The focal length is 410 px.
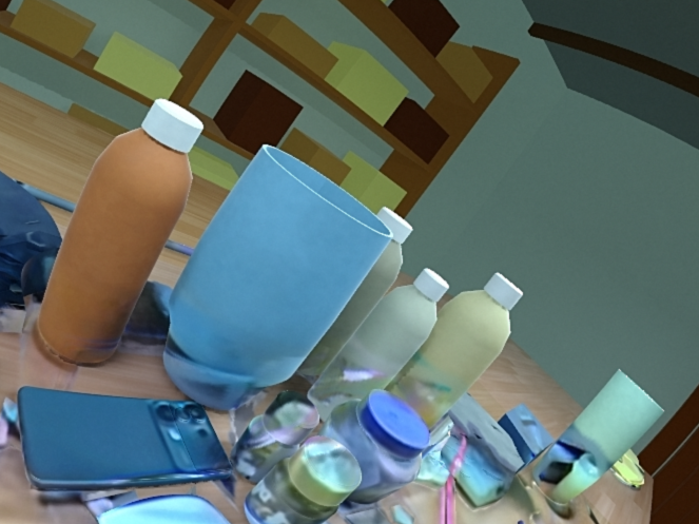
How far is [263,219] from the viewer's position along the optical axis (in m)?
0.277

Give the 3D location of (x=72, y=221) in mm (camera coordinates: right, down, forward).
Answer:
(-197, -28, 248)

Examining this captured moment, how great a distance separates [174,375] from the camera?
33.2cm

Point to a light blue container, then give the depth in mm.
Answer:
[301, 247], 277 mm

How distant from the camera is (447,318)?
43.5 cm

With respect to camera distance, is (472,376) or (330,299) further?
(472,376)

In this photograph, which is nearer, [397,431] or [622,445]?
[397,431]

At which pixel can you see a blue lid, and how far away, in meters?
(394, 423), 0.347 meters

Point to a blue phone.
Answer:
(124, 437)

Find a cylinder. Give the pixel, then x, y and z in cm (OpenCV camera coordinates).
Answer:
(594,431), at (39.2, 27.7, 55.0)

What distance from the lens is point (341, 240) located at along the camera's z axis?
11.07 inches

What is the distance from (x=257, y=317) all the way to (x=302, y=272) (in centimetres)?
4.7

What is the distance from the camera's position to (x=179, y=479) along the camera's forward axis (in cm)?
24.8

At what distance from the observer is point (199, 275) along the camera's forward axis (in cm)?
29.9

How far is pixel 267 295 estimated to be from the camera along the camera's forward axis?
28.5 cm

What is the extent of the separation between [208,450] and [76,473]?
0.112m

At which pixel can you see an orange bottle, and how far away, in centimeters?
[77, 294], 25.2 centimeters

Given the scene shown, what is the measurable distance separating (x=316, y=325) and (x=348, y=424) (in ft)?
0.336

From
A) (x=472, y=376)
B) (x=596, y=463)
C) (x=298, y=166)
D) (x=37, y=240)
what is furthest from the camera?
(x=596, y=463)

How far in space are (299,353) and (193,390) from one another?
3.98 inches

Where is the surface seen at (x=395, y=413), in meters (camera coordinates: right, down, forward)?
(0.042, 0.140, 0.363)

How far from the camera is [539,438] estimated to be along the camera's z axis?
0.653 m
